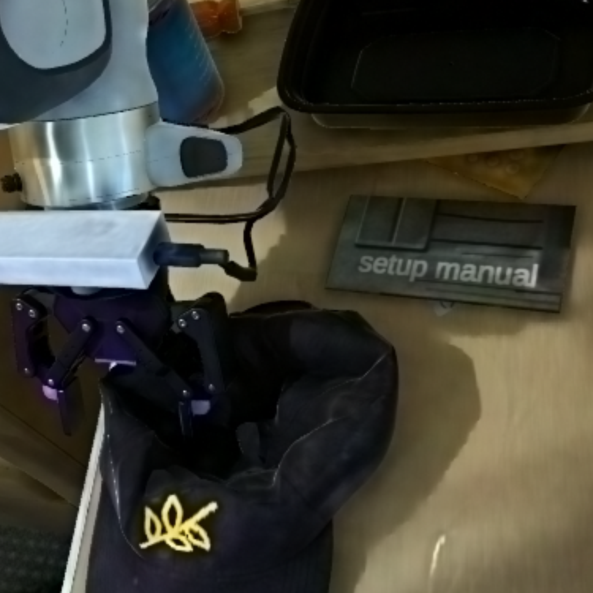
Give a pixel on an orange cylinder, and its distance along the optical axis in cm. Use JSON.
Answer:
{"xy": [211, 21], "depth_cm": 65.7}

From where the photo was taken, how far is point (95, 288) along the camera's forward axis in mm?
394

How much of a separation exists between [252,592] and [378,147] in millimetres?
319

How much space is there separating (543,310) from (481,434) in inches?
3.57

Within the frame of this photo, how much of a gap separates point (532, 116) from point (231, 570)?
341mm

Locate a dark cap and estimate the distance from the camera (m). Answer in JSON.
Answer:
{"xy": [277, 454], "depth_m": 0.504}

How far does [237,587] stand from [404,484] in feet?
0.403

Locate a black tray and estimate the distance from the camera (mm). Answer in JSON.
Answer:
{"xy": [407, 67], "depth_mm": 605}

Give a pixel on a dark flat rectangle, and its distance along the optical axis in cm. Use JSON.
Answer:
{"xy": [479, 253], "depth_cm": 55.6}

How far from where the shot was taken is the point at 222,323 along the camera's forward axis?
1.565 ft

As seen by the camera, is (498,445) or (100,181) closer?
(100,181)

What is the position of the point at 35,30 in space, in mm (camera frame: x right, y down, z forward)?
(-112, -114, 335)

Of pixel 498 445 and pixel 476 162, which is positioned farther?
pixel 476 162

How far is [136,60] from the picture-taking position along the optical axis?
428 millimetres

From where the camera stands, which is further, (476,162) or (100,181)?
(476,162)

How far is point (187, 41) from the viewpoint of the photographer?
57.8cm

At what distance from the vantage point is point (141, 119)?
0.431m

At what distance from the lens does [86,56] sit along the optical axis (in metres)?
0.365

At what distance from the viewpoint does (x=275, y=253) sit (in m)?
0.600

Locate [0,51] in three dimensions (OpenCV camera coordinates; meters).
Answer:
(-0.122, -0.101, 0.320)

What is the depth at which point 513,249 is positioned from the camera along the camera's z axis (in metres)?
0.552
